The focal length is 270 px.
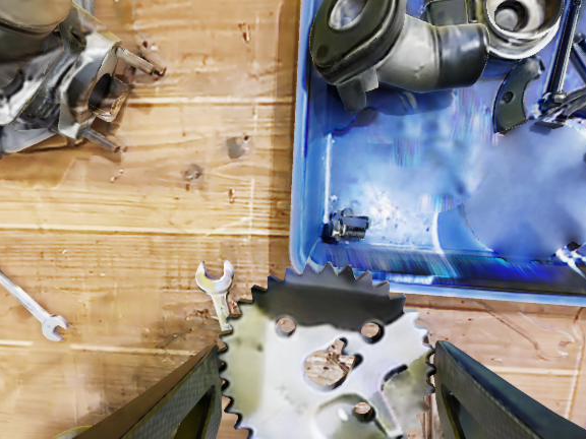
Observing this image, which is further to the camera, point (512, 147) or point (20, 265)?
point (20, 265)

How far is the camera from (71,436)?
0.17m

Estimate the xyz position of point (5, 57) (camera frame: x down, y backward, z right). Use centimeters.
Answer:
(-7.9, -13.9, -13.9)

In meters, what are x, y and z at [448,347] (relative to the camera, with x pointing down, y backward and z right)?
(0.039, -0.079, 0.048)

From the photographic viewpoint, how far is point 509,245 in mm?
180

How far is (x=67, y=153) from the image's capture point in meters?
0.21

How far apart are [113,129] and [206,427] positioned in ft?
0.70

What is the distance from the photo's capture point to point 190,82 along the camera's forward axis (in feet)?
0.65

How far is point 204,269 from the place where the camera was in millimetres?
206

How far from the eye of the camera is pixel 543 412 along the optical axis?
0.05 metres

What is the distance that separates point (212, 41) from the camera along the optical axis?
0.20m

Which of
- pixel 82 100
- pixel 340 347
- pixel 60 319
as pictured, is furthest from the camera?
pixel 60 319

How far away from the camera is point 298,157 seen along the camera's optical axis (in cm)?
15.5

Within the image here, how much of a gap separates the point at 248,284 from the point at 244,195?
0.223ft

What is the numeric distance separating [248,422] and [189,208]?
0.15 metres

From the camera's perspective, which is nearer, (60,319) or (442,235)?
(442,235)

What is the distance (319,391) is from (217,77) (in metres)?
0.20
